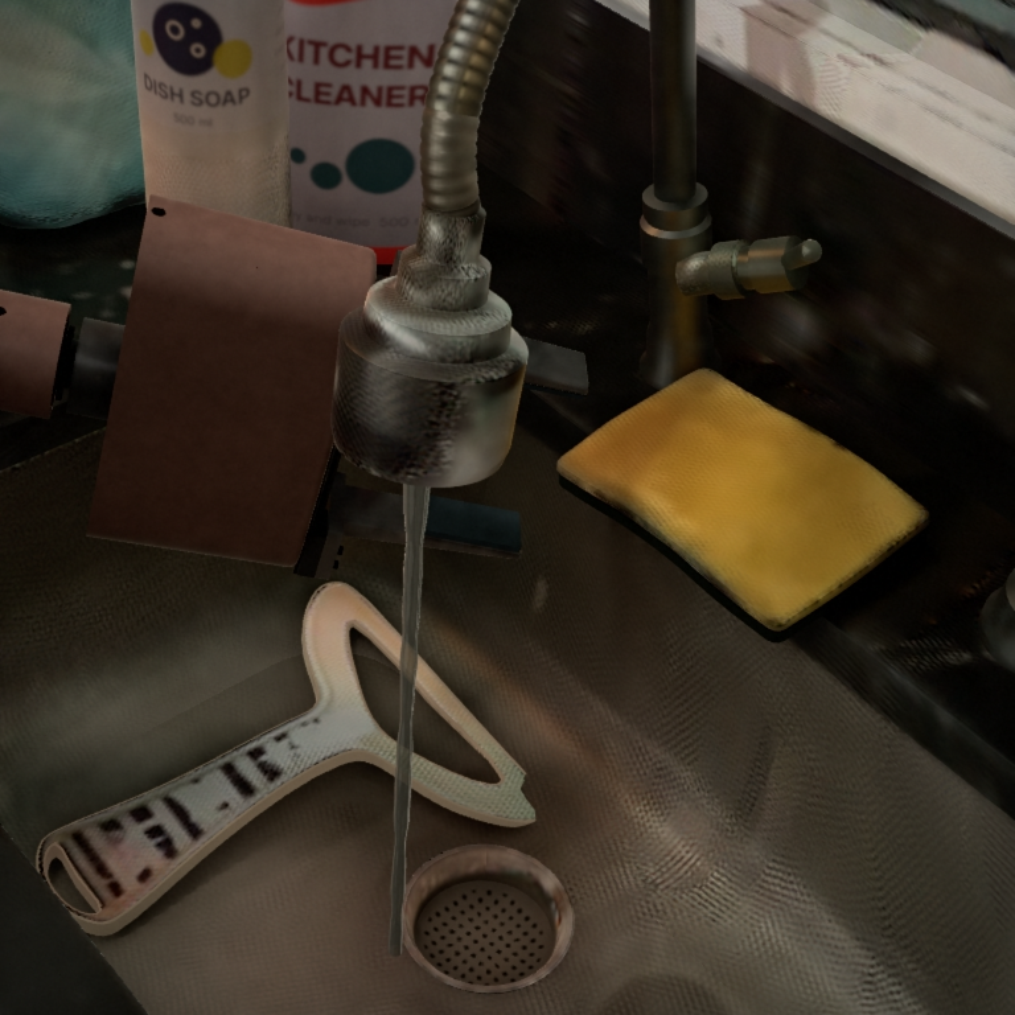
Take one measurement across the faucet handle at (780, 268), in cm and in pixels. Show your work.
Physical size ≈ 2.1 cm
Opposite edges: (776, 238), (783, 290)
Apparent size = √((783 - 776)² + (290 - 238)²) = 52 px
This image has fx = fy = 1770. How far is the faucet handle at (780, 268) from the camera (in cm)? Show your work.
Distance from the camera = focal length · physical size / apparent size = 1770 · 2.1 / 52 = 71.5 cm
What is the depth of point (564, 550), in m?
0.791
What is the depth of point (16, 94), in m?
0.800
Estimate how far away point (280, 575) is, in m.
0.868
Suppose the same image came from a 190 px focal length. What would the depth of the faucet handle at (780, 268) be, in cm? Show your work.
Distance from the camera = focal length · physical size / apparent size = 190 · 2.1 / 52 = 7.7 cm
